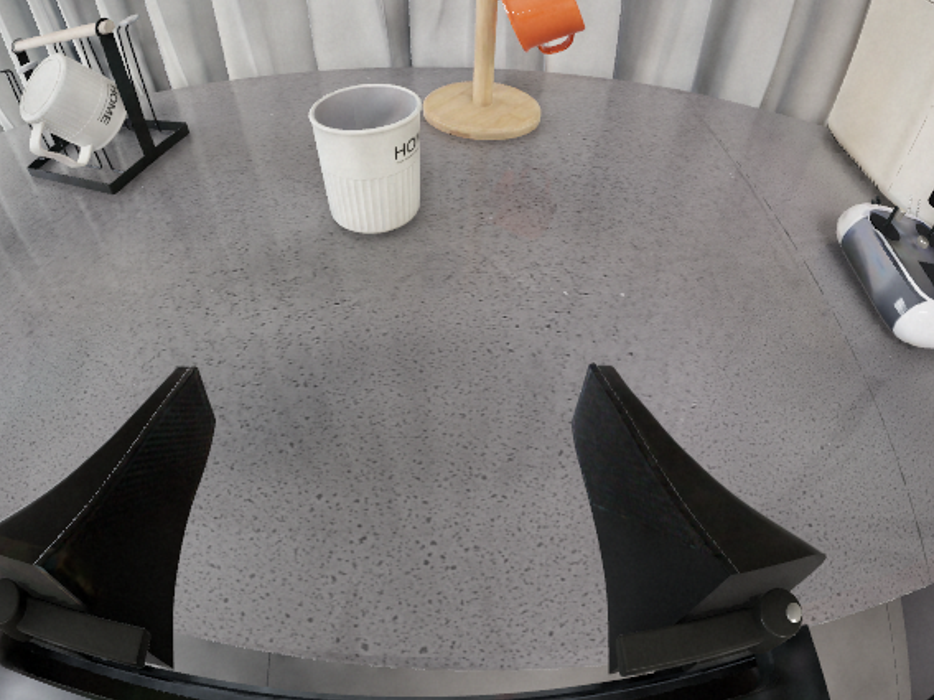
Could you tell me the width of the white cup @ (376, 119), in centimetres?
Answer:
about 7.4 centimetres
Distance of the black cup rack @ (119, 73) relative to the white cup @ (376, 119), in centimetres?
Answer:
about 28.7 centimetres
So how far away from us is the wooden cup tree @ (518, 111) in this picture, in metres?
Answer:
about 0.493 metres
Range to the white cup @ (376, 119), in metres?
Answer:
about 0.382 metres
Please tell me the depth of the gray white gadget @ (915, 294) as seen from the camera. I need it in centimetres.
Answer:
about 27.7 centimetres
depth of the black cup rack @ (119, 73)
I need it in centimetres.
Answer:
about 39.9 centimetres
